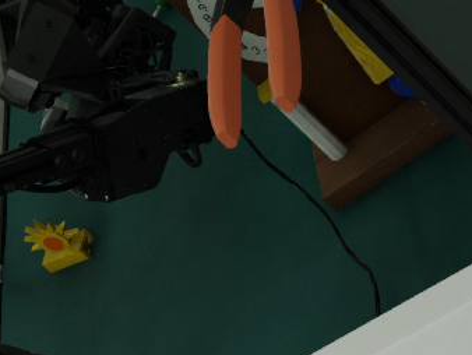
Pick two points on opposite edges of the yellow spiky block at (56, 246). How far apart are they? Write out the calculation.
True size ≈ 6.3 cm
Opposite edges: (23, 240), (89, 253)
Size in the image = √((89 − 23)² + (253 − 240)²) = 67 px
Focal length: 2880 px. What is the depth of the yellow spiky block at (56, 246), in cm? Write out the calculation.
Depth = focal length × true size / size in the image = 2880 × 6.3 / 67 = 270.8 cm
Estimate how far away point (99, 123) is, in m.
2.13
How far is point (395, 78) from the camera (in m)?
2.40
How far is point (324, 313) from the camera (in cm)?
238.5
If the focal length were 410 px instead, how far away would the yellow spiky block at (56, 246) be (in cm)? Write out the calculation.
Depth = focal length × true size / size in the image = 410 × 6.3 / 67 = 38.6 cm
